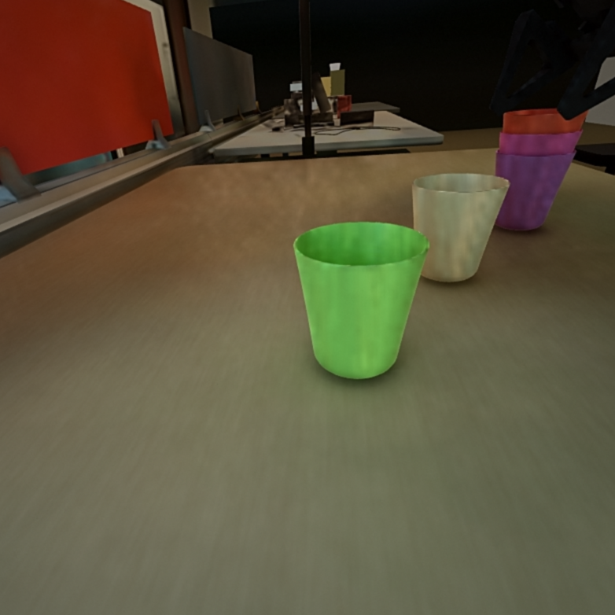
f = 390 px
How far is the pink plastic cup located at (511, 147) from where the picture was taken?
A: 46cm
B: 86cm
A: 46cm

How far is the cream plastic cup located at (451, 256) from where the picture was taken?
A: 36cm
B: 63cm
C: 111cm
A: 36cm

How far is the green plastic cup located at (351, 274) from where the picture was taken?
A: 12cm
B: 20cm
B: 20cm

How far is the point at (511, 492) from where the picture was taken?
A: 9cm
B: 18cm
B: 18cm

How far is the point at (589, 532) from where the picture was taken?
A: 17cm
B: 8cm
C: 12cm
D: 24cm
A: 17cm

